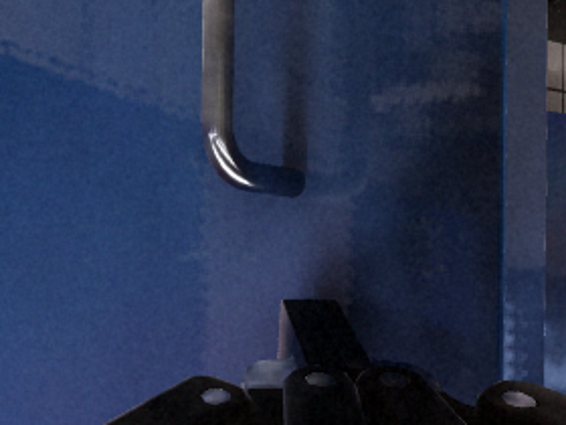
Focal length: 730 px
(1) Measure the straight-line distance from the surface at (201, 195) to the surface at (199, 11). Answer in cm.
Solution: 5.4 cm
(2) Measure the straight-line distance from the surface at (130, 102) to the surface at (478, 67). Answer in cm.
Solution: 11.6 cm
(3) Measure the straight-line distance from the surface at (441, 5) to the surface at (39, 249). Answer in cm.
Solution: 16.9 cm
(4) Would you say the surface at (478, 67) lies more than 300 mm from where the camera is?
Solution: no
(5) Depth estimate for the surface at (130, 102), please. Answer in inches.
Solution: 9.2 in
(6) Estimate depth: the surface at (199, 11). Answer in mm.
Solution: 216 mm
